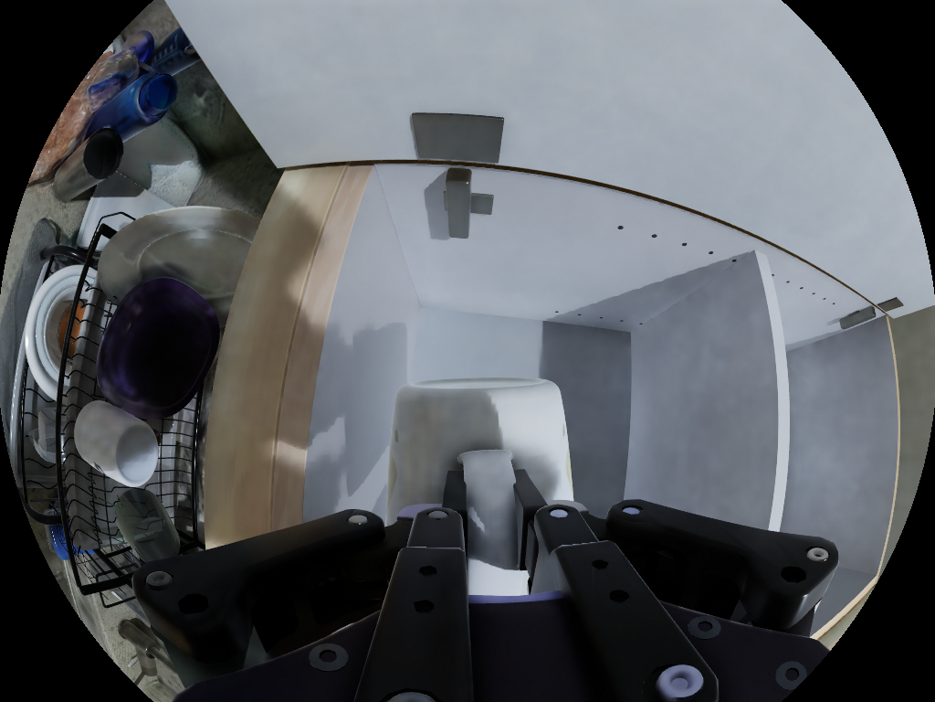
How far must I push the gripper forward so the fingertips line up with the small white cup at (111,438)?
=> 0.059m
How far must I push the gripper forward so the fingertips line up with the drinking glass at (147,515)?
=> 0.096m
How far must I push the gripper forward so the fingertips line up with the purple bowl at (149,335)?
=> 0.124m
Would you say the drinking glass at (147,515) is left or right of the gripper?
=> left
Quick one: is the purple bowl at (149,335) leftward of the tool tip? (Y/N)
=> Y
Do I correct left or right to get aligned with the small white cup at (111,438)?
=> left
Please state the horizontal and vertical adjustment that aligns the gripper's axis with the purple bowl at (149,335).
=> left: 0.371m, up: 0.078m
